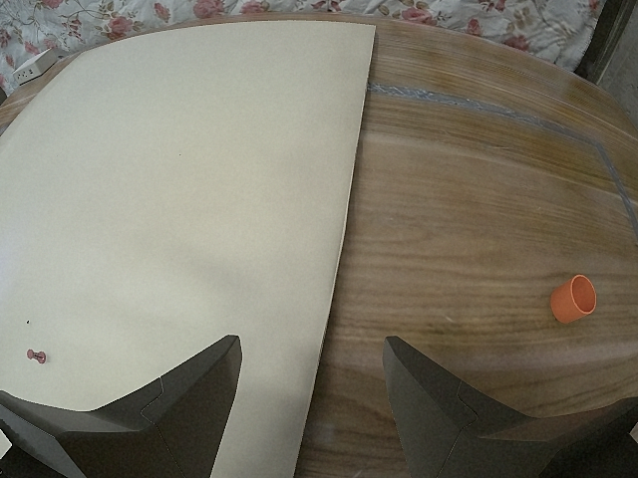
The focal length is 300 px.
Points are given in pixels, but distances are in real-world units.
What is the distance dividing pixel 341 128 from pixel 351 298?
136 mm

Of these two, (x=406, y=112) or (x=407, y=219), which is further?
(x=406, y=112)

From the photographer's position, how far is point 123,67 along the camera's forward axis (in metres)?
0.321

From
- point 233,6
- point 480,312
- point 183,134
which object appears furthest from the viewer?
point 233,6

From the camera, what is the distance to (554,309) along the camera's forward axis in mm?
158

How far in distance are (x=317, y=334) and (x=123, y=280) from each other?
129 mm

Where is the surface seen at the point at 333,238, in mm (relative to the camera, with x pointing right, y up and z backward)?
(9, 0, -178)

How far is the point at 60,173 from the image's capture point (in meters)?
0.216

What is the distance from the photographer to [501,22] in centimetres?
36.3

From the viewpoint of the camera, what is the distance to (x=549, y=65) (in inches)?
14.54

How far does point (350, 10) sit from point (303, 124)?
0.365m

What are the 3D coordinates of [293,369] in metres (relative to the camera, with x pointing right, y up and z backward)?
(-0.013, -0.066, -0.139)

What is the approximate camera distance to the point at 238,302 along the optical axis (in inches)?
6.19

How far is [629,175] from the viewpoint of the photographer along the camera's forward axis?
23.6cm

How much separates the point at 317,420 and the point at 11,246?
0.312m

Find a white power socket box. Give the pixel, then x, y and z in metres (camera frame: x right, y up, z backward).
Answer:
(35, 69), at (-0.699, 0.419, -0.398)

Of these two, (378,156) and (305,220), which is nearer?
(305,220)

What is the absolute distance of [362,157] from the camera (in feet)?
0.747
